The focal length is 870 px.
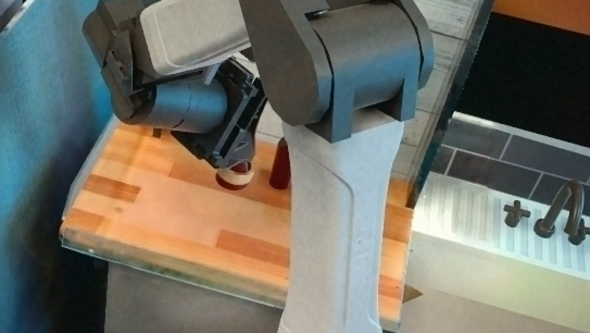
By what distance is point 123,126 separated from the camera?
44.03 inches

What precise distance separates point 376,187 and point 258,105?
32.2 centimetres

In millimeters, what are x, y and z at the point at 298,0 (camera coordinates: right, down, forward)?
(2, -96, 505)

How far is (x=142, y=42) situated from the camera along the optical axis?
2.304ft

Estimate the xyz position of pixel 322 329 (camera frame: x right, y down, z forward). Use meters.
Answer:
(0.019, 0.112, 0.601)

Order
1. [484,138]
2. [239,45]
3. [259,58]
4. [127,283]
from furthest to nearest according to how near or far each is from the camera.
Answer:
[484,138] > [127,283] > [239,45] > [259,58]

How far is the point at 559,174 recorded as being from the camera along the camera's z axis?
113.2 centimetres

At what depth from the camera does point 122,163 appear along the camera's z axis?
107.0 cm

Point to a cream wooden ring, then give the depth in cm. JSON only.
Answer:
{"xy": [230, 179], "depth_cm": 96.3}

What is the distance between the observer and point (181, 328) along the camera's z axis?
1061 mm

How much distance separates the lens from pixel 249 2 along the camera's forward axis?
0.528 meters

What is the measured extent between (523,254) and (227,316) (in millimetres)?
376

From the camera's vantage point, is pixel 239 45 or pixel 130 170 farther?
pixel 130 170

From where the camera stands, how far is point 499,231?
3.660 ft

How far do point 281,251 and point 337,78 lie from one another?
541 mm

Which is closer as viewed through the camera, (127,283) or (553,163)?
(127,283)

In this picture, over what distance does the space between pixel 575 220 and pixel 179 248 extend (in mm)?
455

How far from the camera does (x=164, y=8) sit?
66.8 centimetres
